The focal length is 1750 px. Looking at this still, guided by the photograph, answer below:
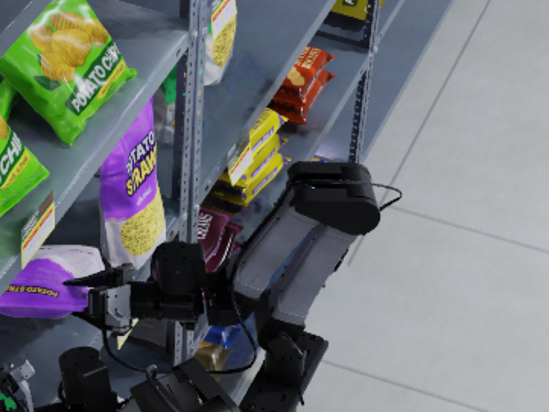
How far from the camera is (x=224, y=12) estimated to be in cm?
296.5

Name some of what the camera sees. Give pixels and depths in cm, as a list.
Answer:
- price card (31, 247): 239.9 cm

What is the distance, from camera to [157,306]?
8.567 ft

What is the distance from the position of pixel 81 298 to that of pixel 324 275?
367 mm

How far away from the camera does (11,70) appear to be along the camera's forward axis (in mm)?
2538

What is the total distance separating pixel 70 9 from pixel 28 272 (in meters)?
0.403

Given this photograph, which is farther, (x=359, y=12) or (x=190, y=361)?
(x=359, y=12)

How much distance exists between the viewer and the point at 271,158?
372.7 centimetres

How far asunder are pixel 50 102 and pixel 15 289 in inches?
11.40

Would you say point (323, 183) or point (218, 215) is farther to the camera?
point (218, 215)

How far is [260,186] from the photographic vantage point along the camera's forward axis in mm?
3714

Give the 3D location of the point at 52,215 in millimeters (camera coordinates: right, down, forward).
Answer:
(-310, 13, 2444)

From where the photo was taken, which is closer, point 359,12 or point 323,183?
point 323,183

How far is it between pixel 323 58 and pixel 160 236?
1100 mm

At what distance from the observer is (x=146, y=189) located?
287.1 cm

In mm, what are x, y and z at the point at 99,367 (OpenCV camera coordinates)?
(-235, 217, 2347)

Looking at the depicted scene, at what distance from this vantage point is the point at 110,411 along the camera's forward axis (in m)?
2.308

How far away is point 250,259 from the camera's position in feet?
8.391
